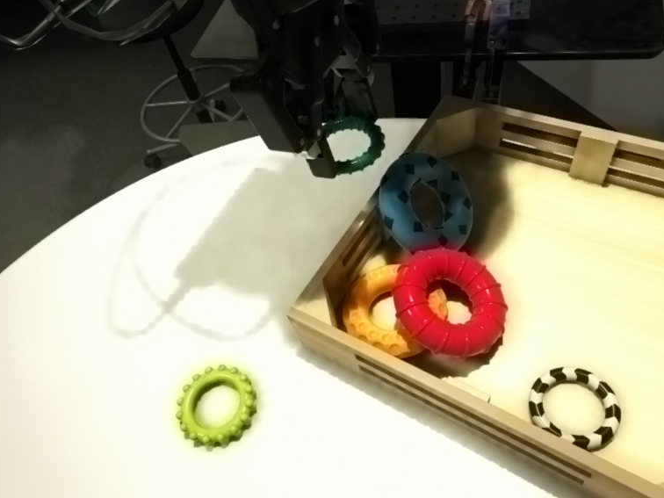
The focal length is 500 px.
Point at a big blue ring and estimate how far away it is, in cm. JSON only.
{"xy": [452, 184], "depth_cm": 44.2}
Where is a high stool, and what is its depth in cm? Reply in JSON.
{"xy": [159, 32], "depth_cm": 156.3}
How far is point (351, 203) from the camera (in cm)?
51.2
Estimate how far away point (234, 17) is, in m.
0.75
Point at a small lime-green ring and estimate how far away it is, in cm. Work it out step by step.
Location: (195, 433)
Edge pixels: (189, 434), (245, 374)
Size in pixels = sqrt((245 - 189)^2 + (434 - 374)^2) = 82 px
Actual size: about 6.4 cm
Depth = focal length * actual size / size in pixels = 500 * 6.4 / 82 = 39.0 cm
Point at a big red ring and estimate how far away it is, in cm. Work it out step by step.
Location: (411, 272)
Edge pixels: (390, 291), (505, 314)
Size in pixels = sqrt((505 - 390)^2 + (314 - 291)^2) = 117 px
Actual size: about 9.1 cm
Depth = focal length * actual size / size in pixels = 500 * 9.1 / 117 = 38.9 cm
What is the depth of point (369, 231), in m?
0.44
